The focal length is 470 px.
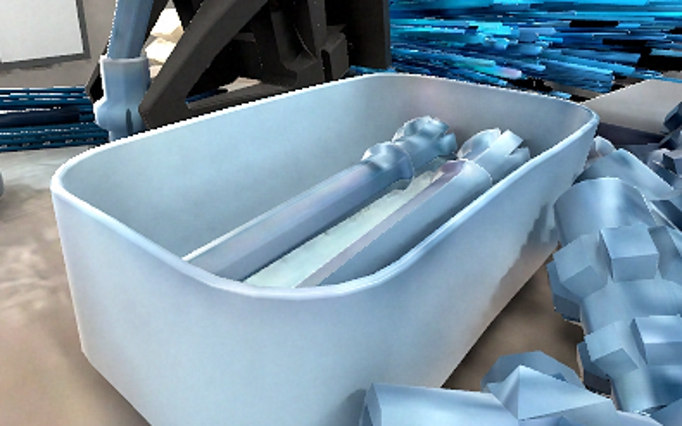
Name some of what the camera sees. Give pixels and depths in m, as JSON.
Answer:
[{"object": "blue-grey plastic stem", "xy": [275, 237], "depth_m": 0.091}]

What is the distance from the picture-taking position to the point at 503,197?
0.074m

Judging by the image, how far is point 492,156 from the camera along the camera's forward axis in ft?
0.408

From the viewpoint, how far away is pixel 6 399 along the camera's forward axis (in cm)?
7.7

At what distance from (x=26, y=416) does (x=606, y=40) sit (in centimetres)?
34.1

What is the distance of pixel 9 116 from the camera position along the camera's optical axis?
0.174 meters

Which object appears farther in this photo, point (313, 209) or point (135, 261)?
point (313, 209)

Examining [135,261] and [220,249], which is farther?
[220,249]

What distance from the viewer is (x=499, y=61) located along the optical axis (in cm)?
27.6

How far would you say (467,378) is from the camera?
94mm

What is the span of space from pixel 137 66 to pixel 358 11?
9.5 centimetres

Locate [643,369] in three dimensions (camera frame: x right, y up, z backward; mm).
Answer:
(41, -22, -72)

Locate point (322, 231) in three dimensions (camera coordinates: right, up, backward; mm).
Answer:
(-5, -4, -102)

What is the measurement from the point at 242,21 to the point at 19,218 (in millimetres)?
94

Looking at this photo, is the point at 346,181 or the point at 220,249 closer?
the point at 220,249

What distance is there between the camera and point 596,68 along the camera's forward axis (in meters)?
0.281

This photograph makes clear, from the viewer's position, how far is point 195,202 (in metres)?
0.103

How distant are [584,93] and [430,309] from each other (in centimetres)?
32.1
